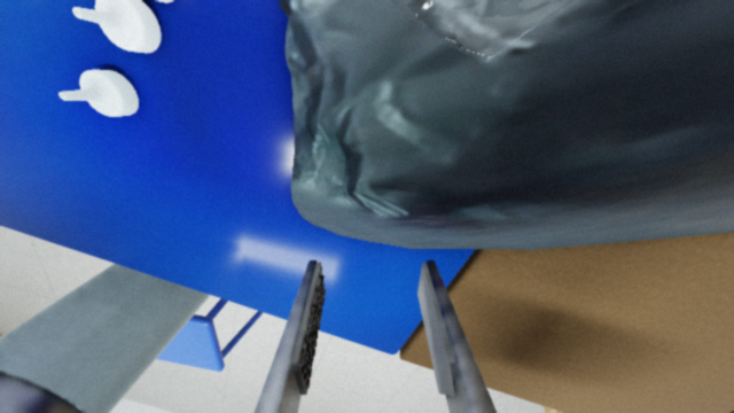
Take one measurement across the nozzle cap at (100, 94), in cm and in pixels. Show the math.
Real span ≈ 3.3 cm
Edge pixels: (95, 109), (109, 70)
Span in pixels = √((109 - 95)² + (109 - 70)²) = 41 px
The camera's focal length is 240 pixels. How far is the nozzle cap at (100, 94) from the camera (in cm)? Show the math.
Distance from the camera = focal length · real span / span in pixels = 240 · 3.3 / 41 = 19.3 cm
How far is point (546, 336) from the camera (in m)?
0.271
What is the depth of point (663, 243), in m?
0.205
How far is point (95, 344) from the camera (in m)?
0.337
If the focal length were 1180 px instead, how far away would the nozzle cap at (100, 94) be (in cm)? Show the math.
Distance from the camera = focal length · real span / span in pixels = 1180 · 3.3 / 41 = 95.0 cm
